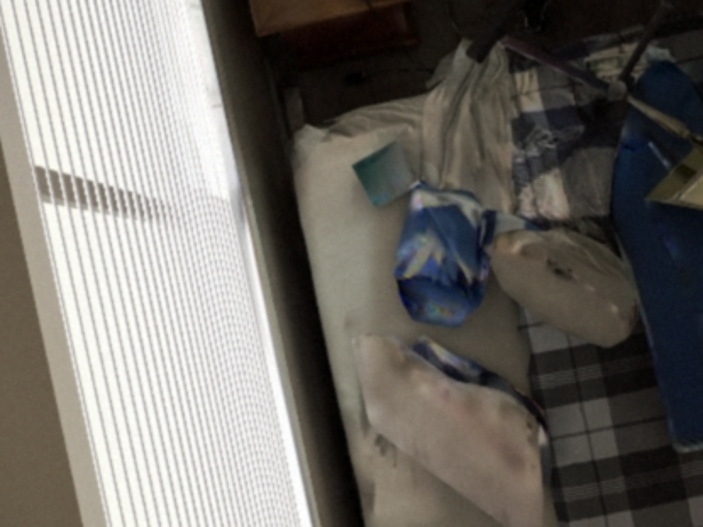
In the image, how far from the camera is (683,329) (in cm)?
228.6

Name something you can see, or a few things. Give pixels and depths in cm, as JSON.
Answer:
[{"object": "pale pillow", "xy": [453, 446], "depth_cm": 227.6}, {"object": "blue ironing board", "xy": [681, 309], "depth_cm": 229.3}, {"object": "white bed sheet", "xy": [453, 144], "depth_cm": 244.0}, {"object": "dark blue patterned pillow", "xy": [461, 370], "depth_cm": 238.6}, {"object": "beige pillow", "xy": [568, 266], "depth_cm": 220.2}]

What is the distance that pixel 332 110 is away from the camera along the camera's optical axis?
3172 mm

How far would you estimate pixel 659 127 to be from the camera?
2.366 meters

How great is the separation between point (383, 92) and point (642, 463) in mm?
1453

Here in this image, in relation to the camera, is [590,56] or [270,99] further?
[270,99]

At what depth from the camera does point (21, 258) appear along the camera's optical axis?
111.0 centimetres

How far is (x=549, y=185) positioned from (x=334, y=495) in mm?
1043

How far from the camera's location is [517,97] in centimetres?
245.9

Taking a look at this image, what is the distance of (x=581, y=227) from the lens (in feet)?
7.893

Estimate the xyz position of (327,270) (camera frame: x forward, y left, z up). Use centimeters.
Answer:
(251.1, 6.0, -1.8)

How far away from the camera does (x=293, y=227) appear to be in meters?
3.001

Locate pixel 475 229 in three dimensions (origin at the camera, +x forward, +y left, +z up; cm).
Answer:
(240.6, -30.9, 8.4)

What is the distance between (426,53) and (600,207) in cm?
99.0

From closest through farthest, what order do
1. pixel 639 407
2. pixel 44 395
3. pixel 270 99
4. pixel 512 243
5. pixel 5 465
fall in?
pixel 5 465 < pixel 44 395 < pixel 512 243 < pixel 639 407 < pixel 270 99

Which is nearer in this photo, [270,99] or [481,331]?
[481,331]

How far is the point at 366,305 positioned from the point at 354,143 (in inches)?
16.46

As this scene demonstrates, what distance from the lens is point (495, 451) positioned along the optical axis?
7.478ft
